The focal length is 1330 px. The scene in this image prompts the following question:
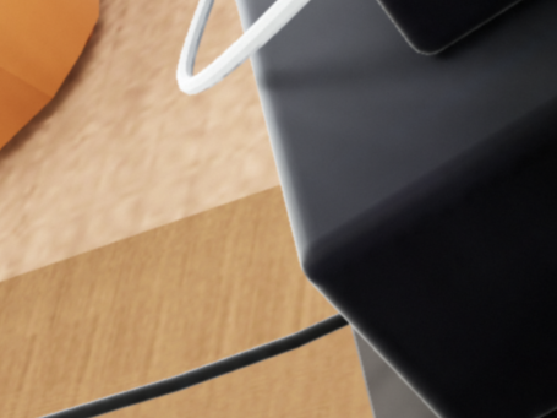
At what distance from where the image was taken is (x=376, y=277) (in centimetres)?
26.9

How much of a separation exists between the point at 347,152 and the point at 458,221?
0.102 feet

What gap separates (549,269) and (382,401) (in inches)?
3.16

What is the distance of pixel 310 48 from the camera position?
313 millimetres

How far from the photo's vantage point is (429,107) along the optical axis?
275 millimetres

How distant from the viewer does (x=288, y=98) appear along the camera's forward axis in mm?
305

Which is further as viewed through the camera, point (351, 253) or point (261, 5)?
point (261, 5)

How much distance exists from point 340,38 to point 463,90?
0.150 ft

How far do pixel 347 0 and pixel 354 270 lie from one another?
0.258 feet

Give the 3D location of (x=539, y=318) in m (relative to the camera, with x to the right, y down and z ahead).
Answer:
(0.056, 0.023, 0.284)

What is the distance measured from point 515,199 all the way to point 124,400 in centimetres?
11.3

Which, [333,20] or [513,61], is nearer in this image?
[513,61]

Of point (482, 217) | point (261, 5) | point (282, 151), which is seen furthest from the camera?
point (261, 5)

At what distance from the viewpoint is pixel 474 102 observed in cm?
26.7

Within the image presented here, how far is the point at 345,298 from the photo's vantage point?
0.272 metres

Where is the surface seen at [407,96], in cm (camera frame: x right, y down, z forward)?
(2.7, -2.4, 28.1)

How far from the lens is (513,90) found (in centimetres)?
26.3

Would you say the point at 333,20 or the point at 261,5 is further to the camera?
the point at 261,5

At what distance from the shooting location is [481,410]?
300 mm

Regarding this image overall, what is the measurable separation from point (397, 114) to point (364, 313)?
42 mm

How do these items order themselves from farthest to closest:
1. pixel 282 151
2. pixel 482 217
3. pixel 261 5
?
1. pixel 261 5
2. pixel 282 151
3. pixel 482 217

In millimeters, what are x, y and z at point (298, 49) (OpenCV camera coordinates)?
(5, -37, 315)

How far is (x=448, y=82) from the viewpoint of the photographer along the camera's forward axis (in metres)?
0.276
